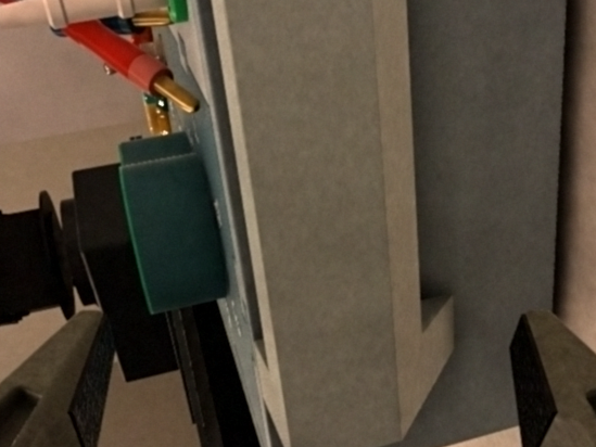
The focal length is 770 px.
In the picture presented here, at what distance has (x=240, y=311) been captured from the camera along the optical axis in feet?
0.633

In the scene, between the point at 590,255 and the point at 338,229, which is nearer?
the point at 338,229

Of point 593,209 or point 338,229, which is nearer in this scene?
point 338,229

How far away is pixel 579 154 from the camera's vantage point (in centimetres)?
17.4

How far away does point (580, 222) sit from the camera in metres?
0.179

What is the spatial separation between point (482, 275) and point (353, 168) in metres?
0.074

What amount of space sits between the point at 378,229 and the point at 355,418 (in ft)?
0.127

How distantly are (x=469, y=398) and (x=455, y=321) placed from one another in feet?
0.083

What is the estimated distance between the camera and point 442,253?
0.578ft

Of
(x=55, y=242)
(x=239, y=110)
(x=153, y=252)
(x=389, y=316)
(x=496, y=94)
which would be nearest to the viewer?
(x=239, y=110)

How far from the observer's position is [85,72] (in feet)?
2.829

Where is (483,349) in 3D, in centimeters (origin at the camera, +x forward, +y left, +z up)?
(19.1, -4.7, -3.2)

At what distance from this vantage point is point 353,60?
0.113 metres

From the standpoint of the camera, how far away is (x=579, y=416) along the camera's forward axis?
0.109 meters

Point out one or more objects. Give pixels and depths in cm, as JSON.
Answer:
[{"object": "red plug", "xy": [154, 73], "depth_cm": 17.5}]

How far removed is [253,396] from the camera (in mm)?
211

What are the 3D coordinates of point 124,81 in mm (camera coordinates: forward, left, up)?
(883, 197, 161)

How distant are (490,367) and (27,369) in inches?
4.66
